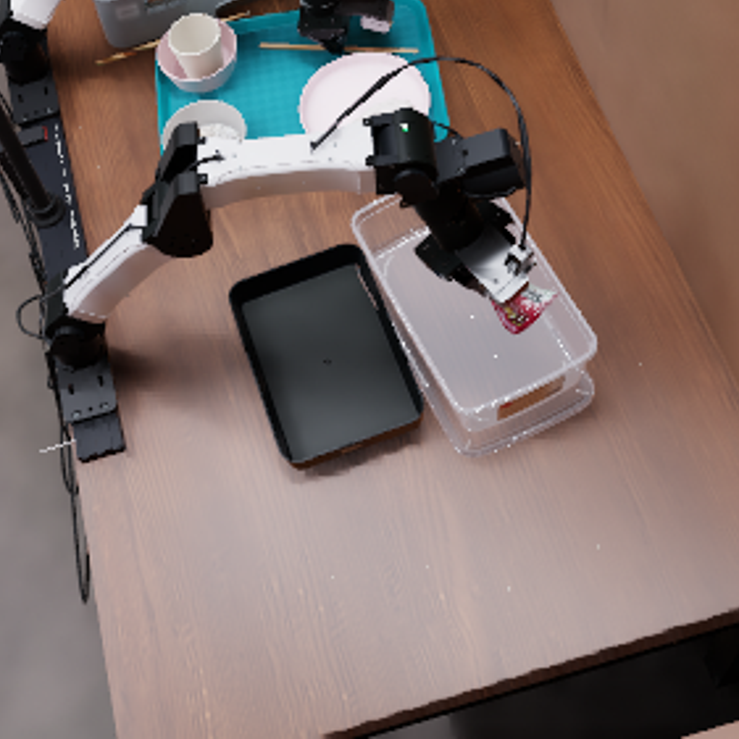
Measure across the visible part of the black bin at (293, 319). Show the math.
Real span ~ 18.8 cm
Edges: (255, 380), (394, 330)
Span in pixels = sqrt((394 - 255)**2 + (380 - 330)**2) = 148 px
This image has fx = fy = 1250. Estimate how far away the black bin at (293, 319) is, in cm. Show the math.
Depth = focal length * real span / span in pixels = 1250 * 18.8 / 148 = 158.8 cm
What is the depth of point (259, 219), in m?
1.732
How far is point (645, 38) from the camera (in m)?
1.471
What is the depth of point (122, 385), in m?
1.635
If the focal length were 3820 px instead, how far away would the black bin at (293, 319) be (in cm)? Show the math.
Depth = focal length * real span / span in pixels = 3820 * 18.8 / 148 = 485.2 cm
